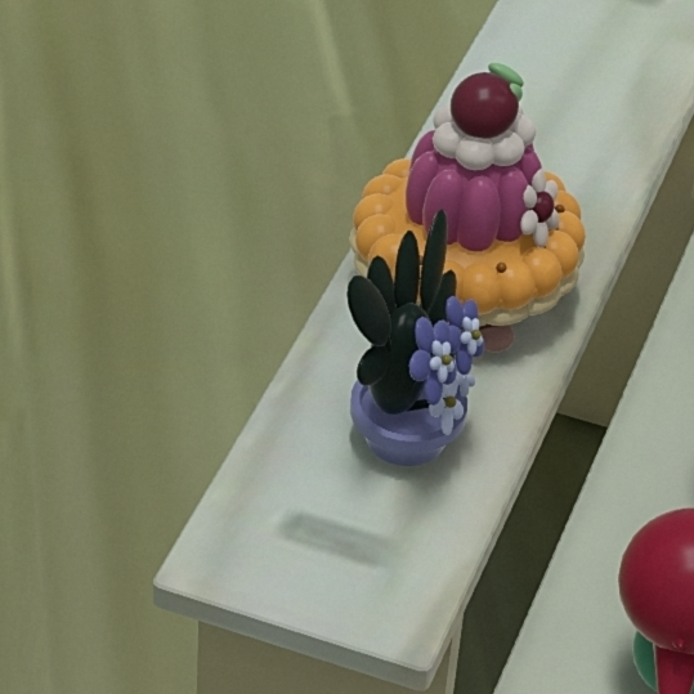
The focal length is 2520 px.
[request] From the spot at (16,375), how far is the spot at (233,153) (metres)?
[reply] 0.142 metres
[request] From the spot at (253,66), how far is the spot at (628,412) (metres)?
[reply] 0.338 metres
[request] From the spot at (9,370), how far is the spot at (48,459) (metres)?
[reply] 0.044 metres
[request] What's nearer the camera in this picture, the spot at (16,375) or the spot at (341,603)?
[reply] the spot at (341,603)
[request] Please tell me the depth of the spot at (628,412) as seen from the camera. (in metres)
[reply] 0.681 metres
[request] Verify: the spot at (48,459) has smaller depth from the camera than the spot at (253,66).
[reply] yep
